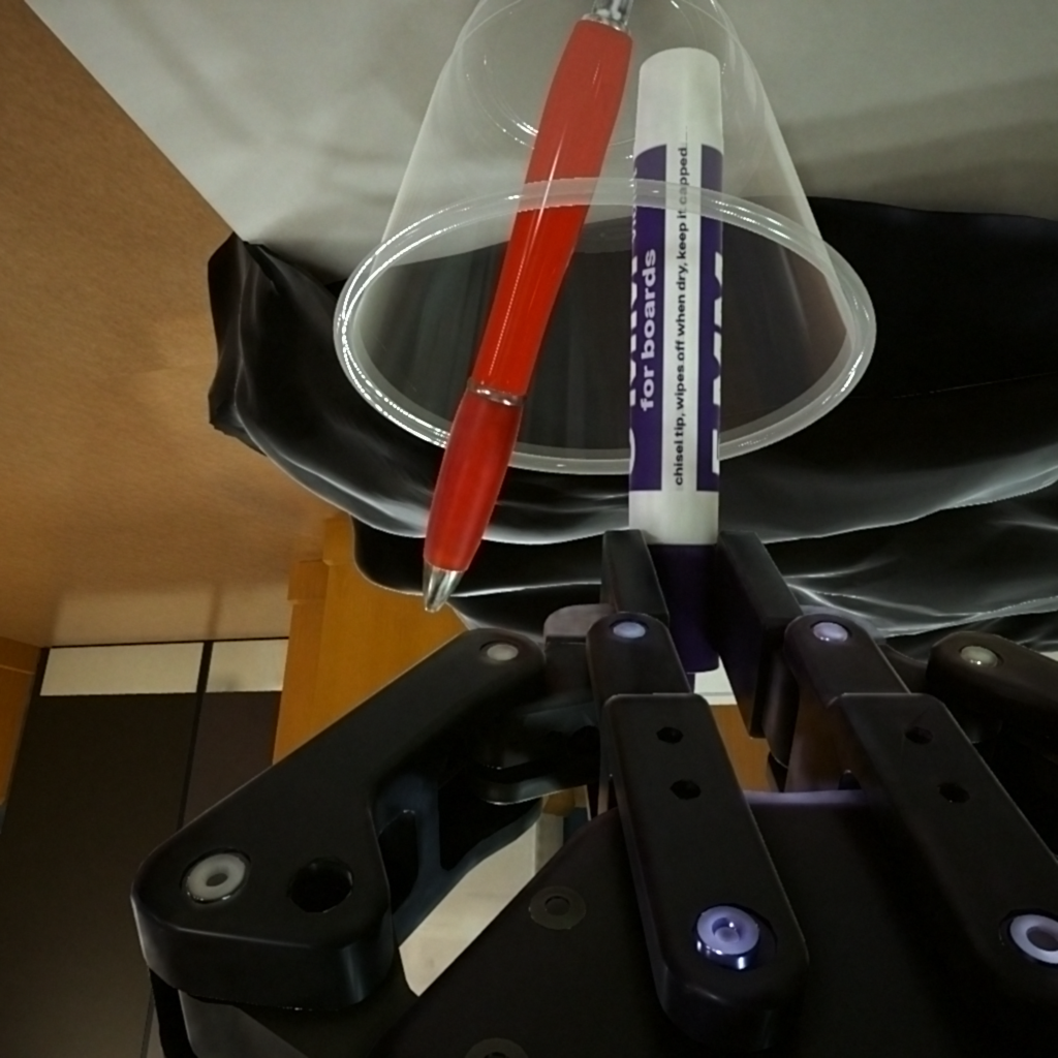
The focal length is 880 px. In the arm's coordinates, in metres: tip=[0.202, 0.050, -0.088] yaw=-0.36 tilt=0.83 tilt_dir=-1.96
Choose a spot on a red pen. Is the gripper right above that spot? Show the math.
Red pen: pixel (489, 460)
Going straight down, the gripper lands at: (672, 543)
Gap right in the picture: about -0.037 m
Gap up in the picture: about -0.007 m, ignoring height (the point only appears above the landing spot because of the viewpoint)
Picture right, in the arm's axes = (cos(yaw), sin(yaw)) = (cos(-0.36), sin(-0.36)) = (0.936, -0.352)
Picture up, in the arm's axes = (-sin(yaw), cos(yaw)) = (0.352, 0.936)
Move = gap right * picture right + gap up * picture up = -0.037 * (0.936, -0.352) + (-0.007) * (0.352, 0.936) = (-0.037, 0.006) m
Target = tip + move = (0.202, 0.050) + (-0.037, 0.006) = (0.165, 0.056) m
Length of the move = sqrt((-0.037)^2 + 0.006^2) = 0.037 m
Lined up (within 0.02 m)? 0.037 >= 0.02, so no
